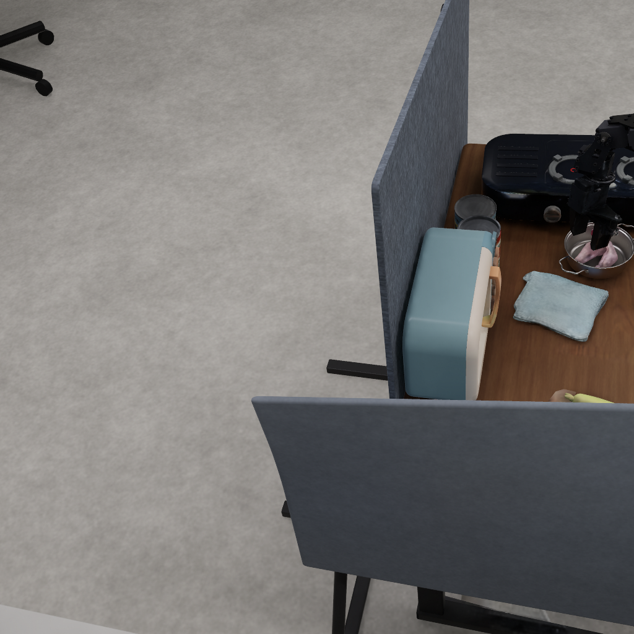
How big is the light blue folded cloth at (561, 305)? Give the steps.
Actual size ≈ 11.2 cm
Opposite edges: (521, 292), (595, 316)
Size in pixels = √((595 − 521)² + (316 − 292)²) = 78 px
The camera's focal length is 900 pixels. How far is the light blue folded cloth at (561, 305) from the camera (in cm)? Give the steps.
Depth = focal length × actual size ÷ size in pixels = 900 × 11.2 ÷ 78 = 129.2 cm
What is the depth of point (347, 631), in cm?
171.3
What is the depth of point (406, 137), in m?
1.063
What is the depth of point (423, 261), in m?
1.200
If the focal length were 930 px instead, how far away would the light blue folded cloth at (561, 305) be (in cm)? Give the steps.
Depth = focal length × actual size ÷ size in pixels = 930 × 11.2 ÷ 78 = 133.5 cm
